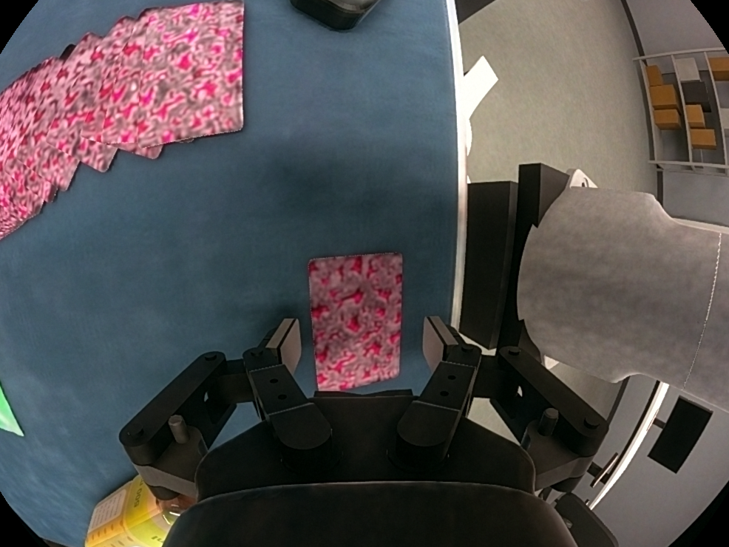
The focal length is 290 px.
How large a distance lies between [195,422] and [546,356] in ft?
0.877

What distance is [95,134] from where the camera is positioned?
95 millimetres

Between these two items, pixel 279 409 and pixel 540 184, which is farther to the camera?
pixel 540 184

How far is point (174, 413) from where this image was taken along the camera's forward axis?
2.61 inches

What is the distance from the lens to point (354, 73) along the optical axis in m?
0.142

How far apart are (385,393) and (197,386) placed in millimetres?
62

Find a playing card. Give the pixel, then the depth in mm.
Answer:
(211, 100), 115 mm

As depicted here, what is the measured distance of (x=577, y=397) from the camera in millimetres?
69

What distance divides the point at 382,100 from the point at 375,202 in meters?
0.063

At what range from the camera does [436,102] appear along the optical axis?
163 mm

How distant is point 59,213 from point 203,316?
0.110 m

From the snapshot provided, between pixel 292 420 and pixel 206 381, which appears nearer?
pixel 292 420

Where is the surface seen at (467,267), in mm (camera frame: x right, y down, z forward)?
(93, -6, 254)

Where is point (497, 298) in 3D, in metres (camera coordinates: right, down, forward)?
(0.108, 0.020, 0.219)

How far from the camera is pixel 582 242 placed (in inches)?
6.26

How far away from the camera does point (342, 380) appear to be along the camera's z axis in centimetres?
17.8

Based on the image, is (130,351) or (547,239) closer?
(130,351)

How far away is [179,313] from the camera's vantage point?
136 millimetres
